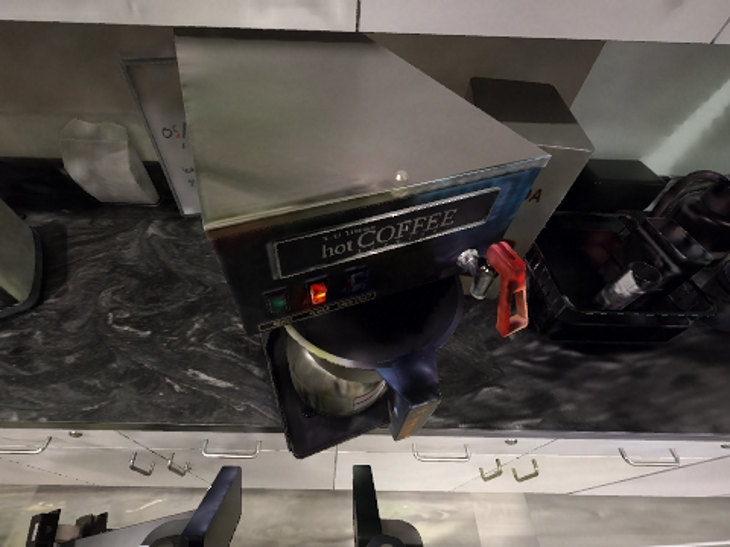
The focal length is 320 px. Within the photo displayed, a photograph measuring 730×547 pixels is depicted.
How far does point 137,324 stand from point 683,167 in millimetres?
1354

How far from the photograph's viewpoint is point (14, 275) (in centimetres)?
54.8

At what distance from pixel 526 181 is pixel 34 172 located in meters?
1.134

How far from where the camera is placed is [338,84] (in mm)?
279

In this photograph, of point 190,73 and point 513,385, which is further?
point 513,385

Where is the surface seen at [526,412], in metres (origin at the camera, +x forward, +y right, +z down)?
(0.559, 0.265, 0.232)

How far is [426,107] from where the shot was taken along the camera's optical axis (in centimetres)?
25.8

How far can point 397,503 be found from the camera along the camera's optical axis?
116.7 centimetres

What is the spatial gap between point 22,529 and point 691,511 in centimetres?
235.7

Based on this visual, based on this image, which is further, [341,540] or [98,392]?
[341,540]

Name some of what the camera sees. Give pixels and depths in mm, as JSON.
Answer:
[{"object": "black rectangular basket", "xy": [558, 268], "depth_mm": 783}]

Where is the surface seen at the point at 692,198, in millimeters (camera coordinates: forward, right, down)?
(812, 752, -176)

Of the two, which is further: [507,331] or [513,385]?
[513,385]

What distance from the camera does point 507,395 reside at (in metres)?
0.574

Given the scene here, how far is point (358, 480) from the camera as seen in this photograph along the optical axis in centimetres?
11.8

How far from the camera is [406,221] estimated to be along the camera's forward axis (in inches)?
8.12

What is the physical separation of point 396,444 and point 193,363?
412mm

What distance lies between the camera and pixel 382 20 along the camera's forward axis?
0.349 metres
